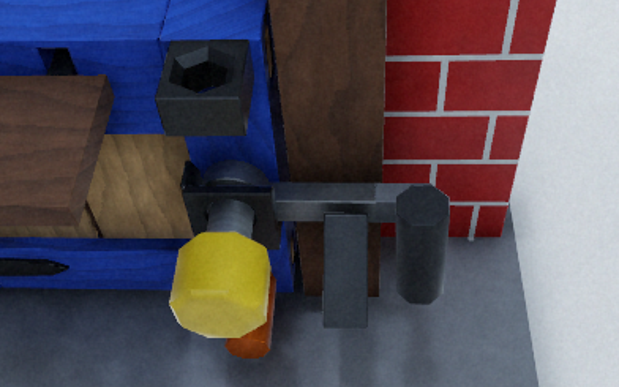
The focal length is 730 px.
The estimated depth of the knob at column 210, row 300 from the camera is 128 millimeters.
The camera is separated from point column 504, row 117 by 164 millimeters.
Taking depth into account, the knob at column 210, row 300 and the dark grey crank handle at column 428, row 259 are 39 millimeters apart.
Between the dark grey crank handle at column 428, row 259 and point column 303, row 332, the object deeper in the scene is point column 303, row 332.
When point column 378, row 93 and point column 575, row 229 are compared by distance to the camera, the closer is point column 378, row 93.
